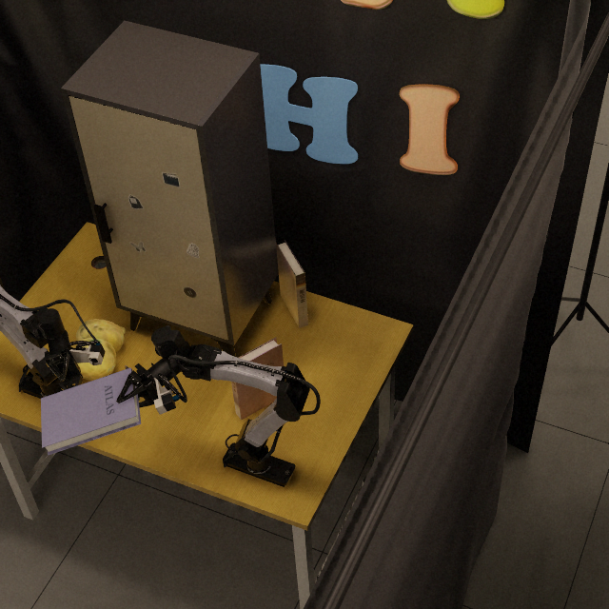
(1) What's the camera's distance to the grey cabinet located at column 132, row 97?
Solution: 9.1ft
(2) Camera-to-point at column 213, row 72 range?
Solution: 9.2ft
(3) How much depth separates the lavender book located at column 64, row 428 from the point at column 77, row 327?
Solution: 2.4ft
(4) What's the camera depth reading for the beige book located at column 287, row 275?
Solution: 11.1ft
(5) Range to the point at column 296, row 423?
Solution: 10.6ft
(6) need distance the lavender book located at column 64, row 428 to the grey cabinet located at column 132, row 97
Solution: 2.7ft
(7) please estimate depth for the point at column 39, row 124
Solution: 12.2ft
(8) Estimate the true distance between the beige book located at column 287, row 275 and the point at column 331, row 307.
Solution: 0.7ft
